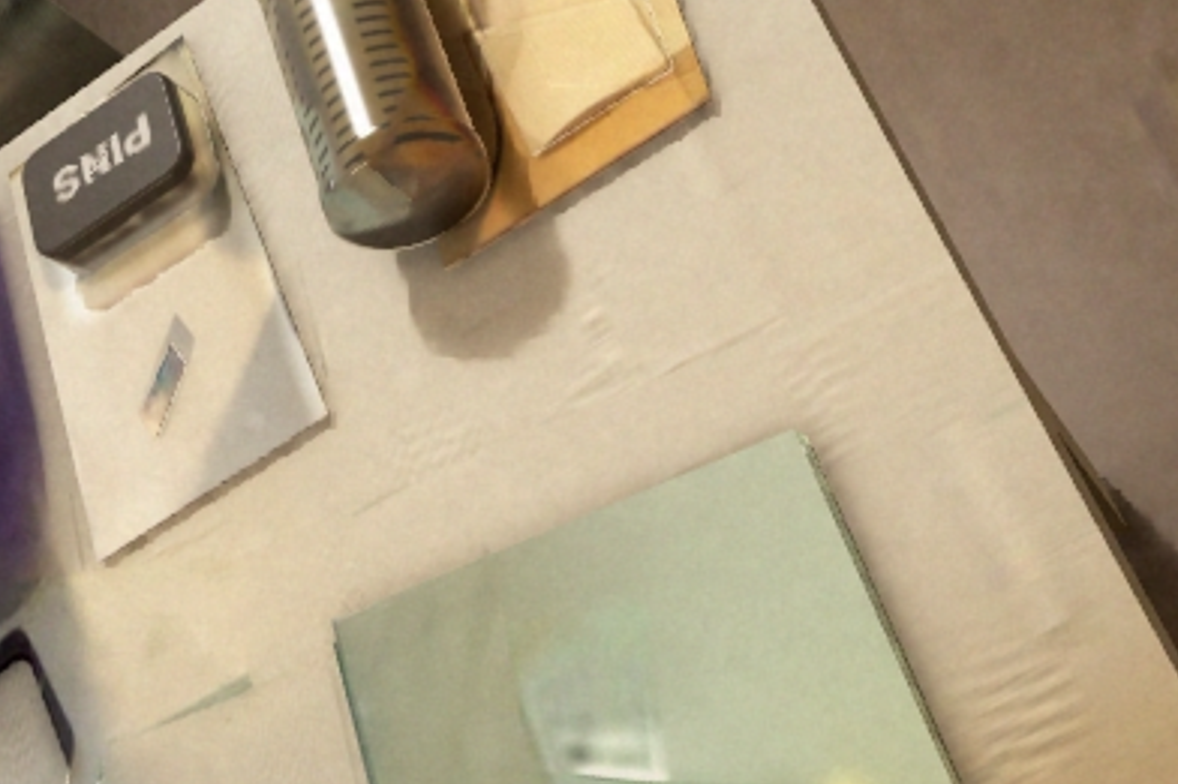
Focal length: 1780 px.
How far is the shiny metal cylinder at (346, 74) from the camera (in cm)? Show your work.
Actual size ≈ 7.2 cm
Edges: (288, 94), (441, 43)
Size in the image = √((441 - 288)² + (94 - 43)²) = 161 px
Distance = focal length · actual size / size in the image = 1780 · 7.2 / 161 = 79.6 cm
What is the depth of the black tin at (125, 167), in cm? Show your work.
Actual size ≈ 10.4 cm
Edges: (32, 231), (203, 116)
Size in the image = √((203 - 32)² + (231 - 116)²) = 206 px
Distance = focal length · actual size / size in the image = 1780 · 10.4 / 206 = 89.9 cm
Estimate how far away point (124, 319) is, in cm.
89.0
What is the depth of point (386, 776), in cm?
73.1
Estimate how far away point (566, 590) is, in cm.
72.0
